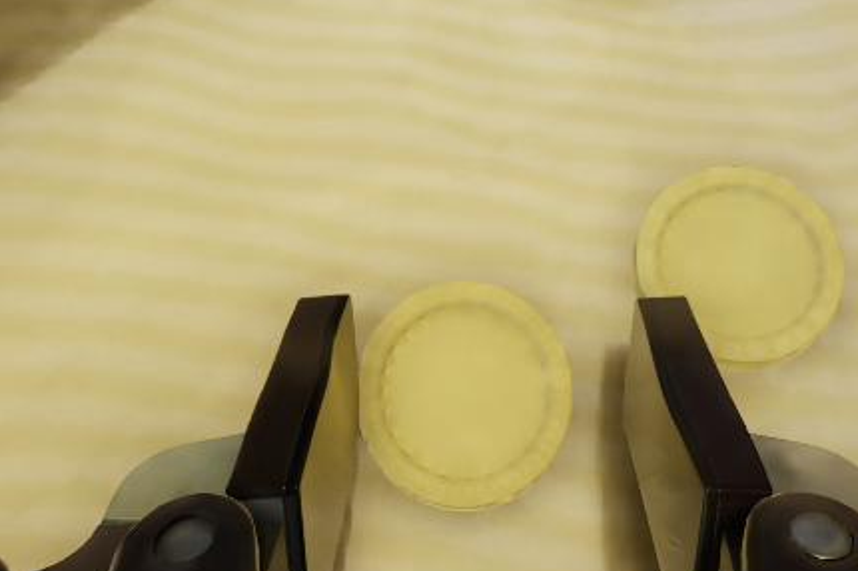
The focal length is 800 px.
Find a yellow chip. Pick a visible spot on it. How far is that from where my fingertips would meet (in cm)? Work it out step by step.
Where the fingertips would meet: at (491, 357), depth ≈ 11.4 cm
Yellow chip: at (479, 420), depth ≈ 11.5 cm
Forward = object depth - fingertip depth = 11.5 - 11.4 = 0.1 cm
Right of the fingertips ≈ -0.2 cm
Down from the fingertips ≈ 0.9 cm
Distance = sqrt(forward^2 + right^2 + down^2) = sqrt(0.1^2 + (-0.2)^2 + 0.9^2) = 0.9 cm
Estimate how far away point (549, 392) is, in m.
0.12
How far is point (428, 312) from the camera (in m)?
0.12
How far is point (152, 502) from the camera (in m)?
0.08
